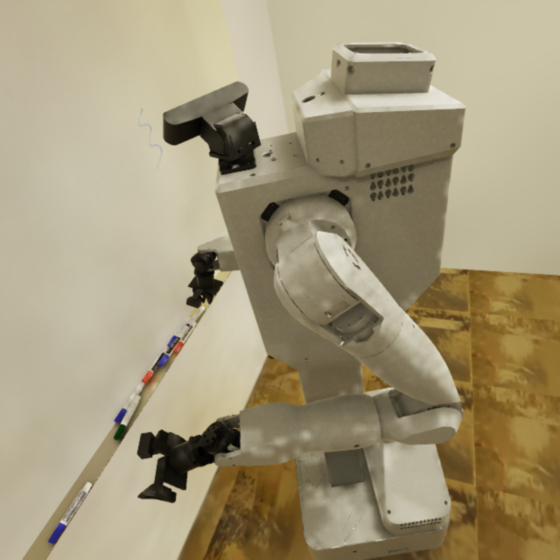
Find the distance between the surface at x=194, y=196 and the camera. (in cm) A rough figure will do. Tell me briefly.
140 cm.

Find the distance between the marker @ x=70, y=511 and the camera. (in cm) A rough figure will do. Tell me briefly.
92 cm.

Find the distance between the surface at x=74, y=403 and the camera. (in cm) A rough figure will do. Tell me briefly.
98 cm.

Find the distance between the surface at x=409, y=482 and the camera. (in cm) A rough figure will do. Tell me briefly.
122 cm.

